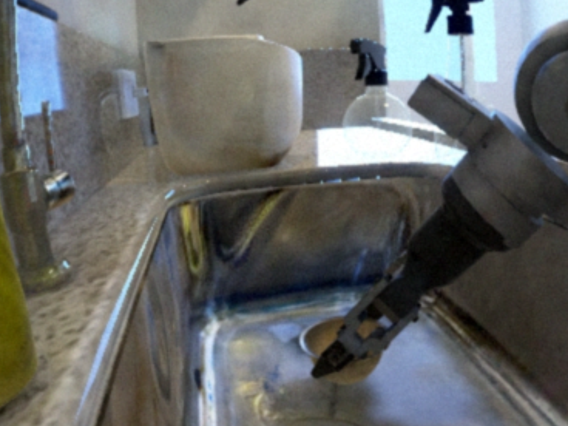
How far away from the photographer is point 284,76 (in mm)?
521

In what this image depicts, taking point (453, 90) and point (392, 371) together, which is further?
point (392, 371)

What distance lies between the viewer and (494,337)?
443mm

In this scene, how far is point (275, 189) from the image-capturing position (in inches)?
21.76

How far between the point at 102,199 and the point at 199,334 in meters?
0.190

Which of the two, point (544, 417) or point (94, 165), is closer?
point (544, 417)

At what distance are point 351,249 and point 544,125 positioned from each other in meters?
0.374

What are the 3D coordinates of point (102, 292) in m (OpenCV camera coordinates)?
(-0.099, 0.043, 0.232)

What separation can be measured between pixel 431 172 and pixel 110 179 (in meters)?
0.417

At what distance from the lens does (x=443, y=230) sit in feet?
0.977

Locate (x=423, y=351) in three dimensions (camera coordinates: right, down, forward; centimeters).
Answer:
(15.5, 15.2, 47.0)

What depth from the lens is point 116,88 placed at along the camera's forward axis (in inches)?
25.30

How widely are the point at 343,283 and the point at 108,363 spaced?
0.443 meters

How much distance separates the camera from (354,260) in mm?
590

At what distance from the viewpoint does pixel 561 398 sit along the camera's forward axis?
1.075 feet

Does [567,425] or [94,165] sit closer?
[567,425]

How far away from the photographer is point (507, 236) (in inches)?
10.63
